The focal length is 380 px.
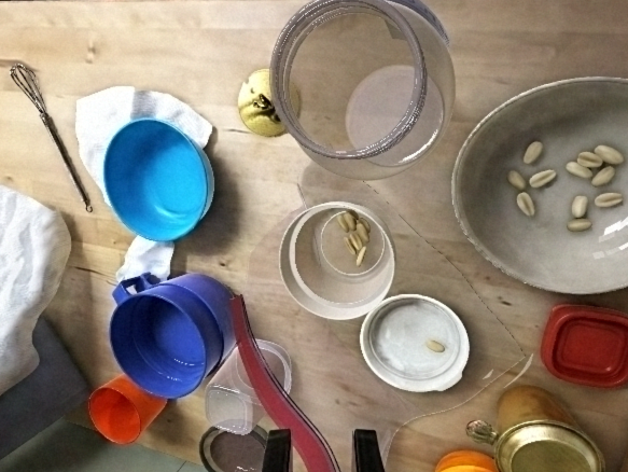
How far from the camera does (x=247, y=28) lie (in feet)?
1.131

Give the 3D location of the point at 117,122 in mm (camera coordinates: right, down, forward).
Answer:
(-205, -118, 397)

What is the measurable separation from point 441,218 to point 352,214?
7.8cm

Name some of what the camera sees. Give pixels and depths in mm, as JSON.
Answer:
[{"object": "tall clear jar", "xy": [333, 60], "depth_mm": 242}, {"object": "small metal whisk", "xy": [57, 146], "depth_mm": 428}, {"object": "blue cup", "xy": [219, 294], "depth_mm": 385}, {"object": "light blue bowl", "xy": [156, 197], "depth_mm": 404}, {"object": "gold container", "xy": [533, 414], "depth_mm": 292}, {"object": "white round tableware", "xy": [404, 337], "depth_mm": 357}]

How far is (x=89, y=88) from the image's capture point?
407 millimetres

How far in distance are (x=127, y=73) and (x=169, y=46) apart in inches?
2.25

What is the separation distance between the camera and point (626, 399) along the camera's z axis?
1.040ft

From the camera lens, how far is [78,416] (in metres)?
0.528

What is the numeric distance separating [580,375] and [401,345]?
0.149 meters

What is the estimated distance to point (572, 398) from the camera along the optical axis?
1.082 feet

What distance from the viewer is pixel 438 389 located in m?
0.344

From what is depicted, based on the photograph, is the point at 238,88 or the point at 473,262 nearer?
the point at 473,262

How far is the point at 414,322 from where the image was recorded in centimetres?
35.1

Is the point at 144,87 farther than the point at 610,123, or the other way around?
the point at 144,87

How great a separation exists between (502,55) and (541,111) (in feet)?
0.186

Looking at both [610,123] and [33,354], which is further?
[33,354]

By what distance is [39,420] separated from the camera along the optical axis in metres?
0.440

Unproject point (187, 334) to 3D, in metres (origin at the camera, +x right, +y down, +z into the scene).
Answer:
(-0.133, 0.104, 0.397)
